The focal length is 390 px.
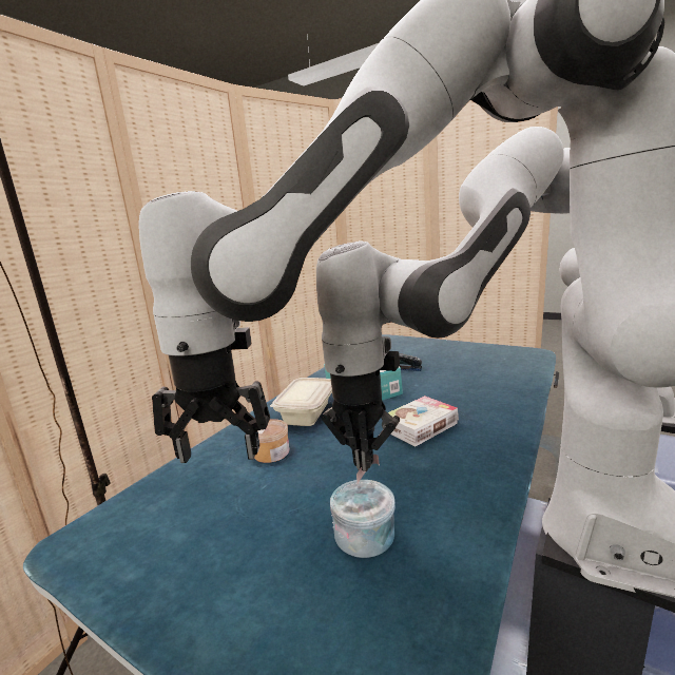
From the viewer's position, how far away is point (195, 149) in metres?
1.427

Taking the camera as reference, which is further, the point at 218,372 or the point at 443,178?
the point at 443,178

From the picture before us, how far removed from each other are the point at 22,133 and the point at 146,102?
1.303 feet

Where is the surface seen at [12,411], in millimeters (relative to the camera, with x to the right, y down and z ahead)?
(-853, 195, 1035)

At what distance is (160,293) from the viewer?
44.1 cm

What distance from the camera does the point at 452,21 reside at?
1.222 feet

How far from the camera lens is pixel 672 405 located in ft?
2.882

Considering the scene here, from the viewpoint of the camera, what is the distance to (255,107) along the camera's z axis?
62.67 inches

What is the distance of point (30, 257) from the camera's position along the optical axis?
0.815m

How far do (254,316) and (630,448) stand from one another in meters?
0.488

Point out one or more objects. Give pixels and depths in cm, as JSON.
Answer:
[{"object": "orange-brown jar", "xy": [278, 449], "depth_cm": 85.3}, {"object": "lidded food container", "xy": [288, 418], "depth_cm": 99.9}, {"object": "snack box", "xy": [423, 427], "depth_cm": 87.8}, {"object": "black pole", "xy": [63, 374], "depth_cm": 88.8}]

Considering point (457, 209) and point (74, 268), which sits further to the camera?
point (457, 209)

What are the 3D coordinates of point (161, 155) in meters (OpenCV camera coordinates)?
(-0.592, -0.614, 1.332)

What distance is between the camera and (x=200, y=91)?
1.420 metres

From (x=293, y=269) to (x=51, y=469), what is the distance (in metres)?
1.180

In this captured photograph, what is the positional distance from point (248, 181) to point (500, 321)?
1.303 meters

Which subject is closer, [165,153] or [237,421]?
[237,421]

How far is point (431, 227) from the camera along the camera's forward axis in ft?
6.123
